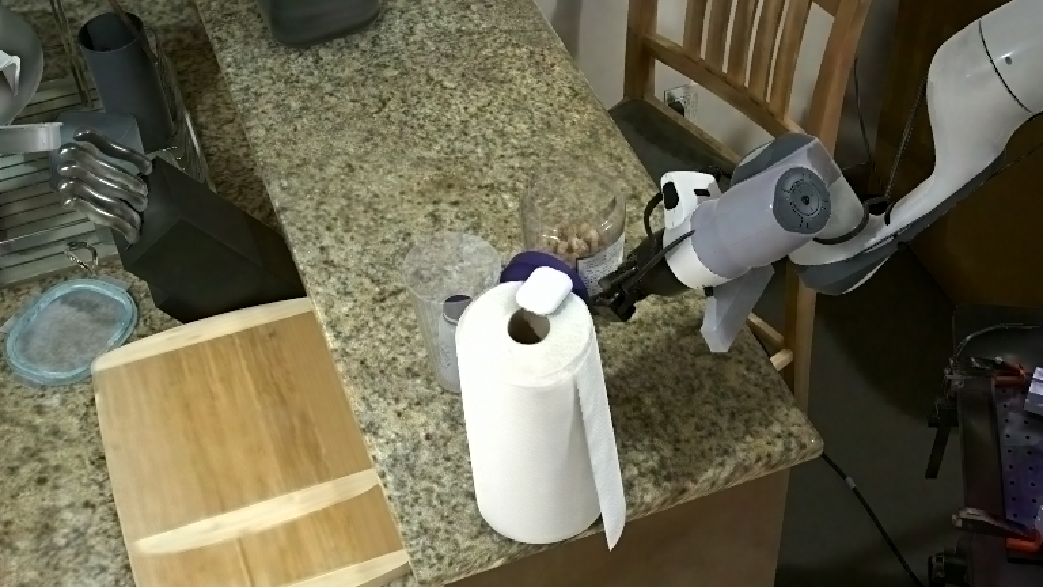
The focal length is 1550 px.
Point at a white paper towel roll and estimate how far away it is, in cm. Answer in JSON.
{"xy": [518, 389], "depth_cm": 151.2}
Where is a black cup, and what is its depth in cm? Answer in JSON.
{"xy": [126, 40], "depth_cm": 230.3}
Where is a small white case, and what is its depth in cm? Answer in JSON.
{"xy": [554, 286], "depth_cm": 156.9}
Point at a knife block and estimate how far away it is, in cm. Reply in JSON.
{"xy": [155, 218], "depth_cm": 199.3}
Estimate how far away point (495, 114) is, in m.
2.213
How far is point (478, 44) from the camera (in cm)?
232.6
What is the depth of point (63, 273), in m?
2.197
